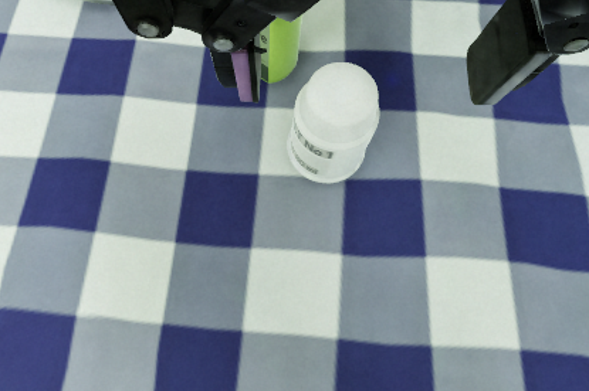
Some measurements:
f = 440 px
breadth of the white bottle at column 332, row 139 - 0.038m
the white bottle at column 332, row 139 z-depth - 0.196m
